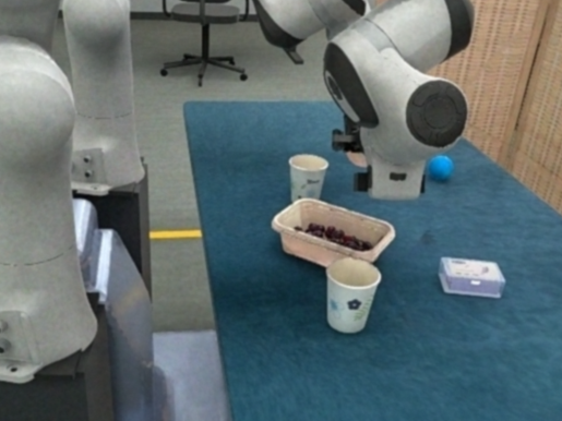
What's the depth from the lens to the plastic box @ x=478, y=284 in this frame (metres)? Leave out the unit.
0.95
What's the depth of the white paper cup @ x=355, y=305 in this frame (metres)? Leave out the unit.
0.83
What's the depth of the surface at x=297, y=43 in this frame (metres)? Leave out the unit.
1.12
